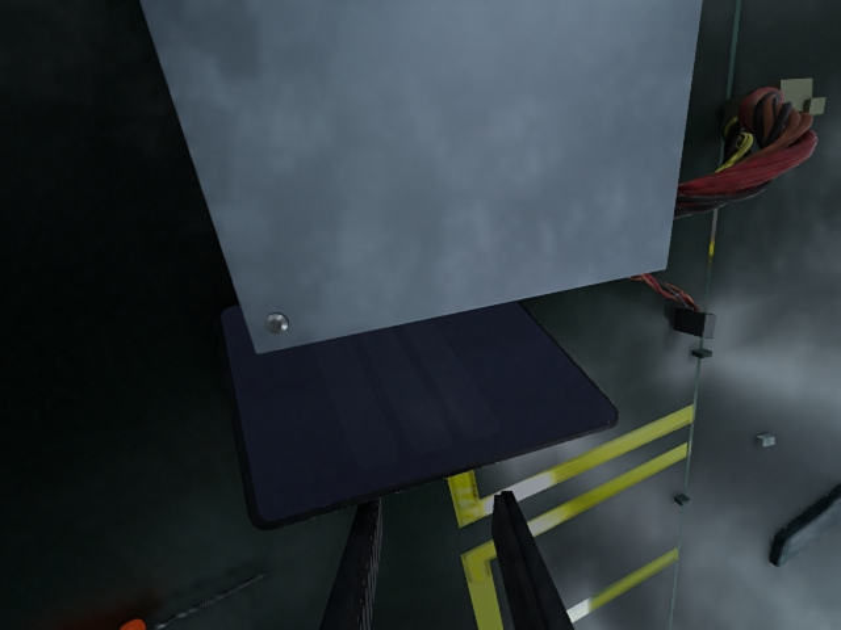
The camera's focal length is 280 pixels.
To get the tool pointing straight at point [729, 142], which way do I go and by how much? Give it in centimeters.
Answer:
Shift 16.2 centimeters right and 15.9 centimeters up.
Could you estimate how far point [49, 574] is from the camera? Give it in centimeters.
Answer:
Close to 15.4 centimeters.
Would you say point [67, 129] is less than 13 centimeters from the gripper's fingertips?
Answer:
No.
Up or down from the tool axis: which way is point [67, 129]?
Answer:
The gripper should go up.
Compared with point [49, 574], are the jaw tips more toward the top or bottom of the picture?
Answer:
The jaw tips are nearer the top of the picture than point [49, 574].
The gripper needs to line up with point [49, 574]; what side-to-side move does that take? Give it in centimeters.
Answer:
It's 21.3 centimeters left.
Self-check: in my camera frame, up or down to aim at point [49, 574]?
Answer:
Go down.
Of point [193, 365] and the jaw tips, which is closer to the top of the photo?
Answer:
Point [193, 365] is closer to the top edge than the jaw tips.
